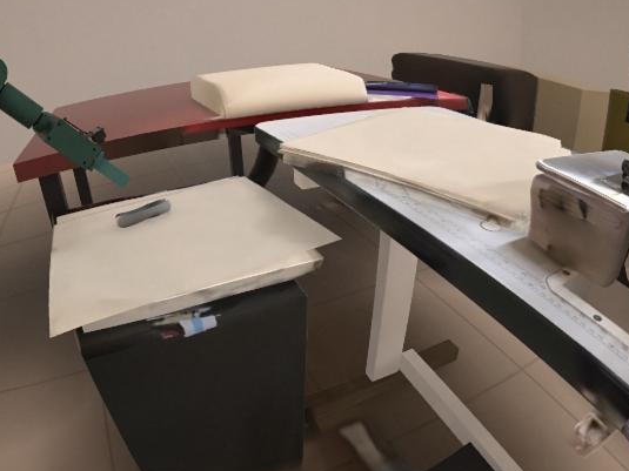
Q: Is the cream fabric panel at (89, 269) less than 0.8 meters out from the lens?
A: yep
Q: Is pixel (350, 174) less than 0.8 meters out from the lens?
A: yep
Q: Is pixel (280, 244) less than 0.5 meters out from the lens?
A: nope
Q: Is pixel (66, 150) less than 0.2 meters out from the lens?
A: nope
Q: Is pixel (327, 92) less than 2 meters out from the lens?
A: yep
Q: Is pixel (342, 98) less than 0.7 meters out from the lens?
A: nope
Q: How far away from the viewer does pixel (275, 466) sit?
A: 0.823 meters
